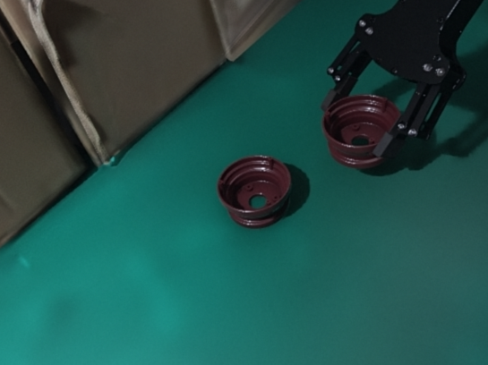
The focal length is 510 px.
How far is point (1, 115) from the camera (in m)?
0.383
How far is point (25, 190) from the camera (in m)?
0.434
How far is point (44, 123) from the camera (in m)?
0.413
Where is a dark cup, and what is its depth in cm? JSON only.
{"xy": [340, 123], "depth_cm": 41.3}
